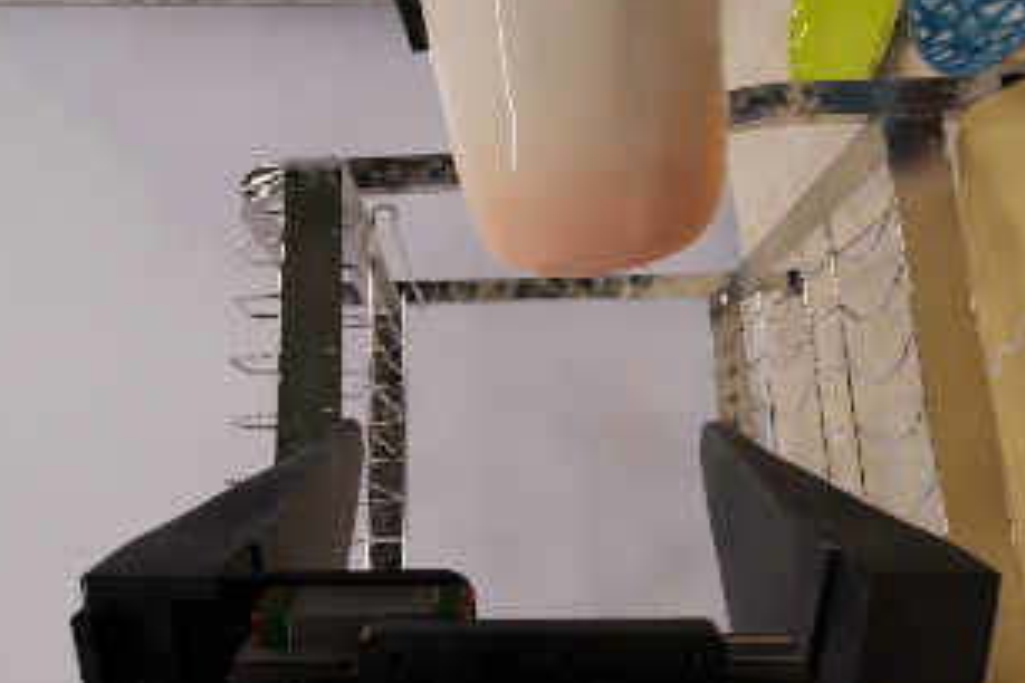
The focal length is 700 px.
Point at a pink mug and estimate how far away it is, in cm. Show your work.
Pixel: (634, 112)
Edge pixels: (445, 119), (723, 63)
Size in pixels = sqrt((723 - 445)^2 + (119 - 63)^2) = 284 px
Real size: about 7.8 cm
Distance = focal length * real size / size in pixels = 700 * 7.8 / 284 = 19.2 cm
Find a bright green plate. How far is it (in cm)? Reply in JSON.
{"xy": [822, 38], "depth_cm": 54.8}
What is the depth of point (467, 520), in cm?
70.2
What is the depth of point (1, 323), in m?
0.746
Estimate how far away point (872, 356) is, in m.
0.499
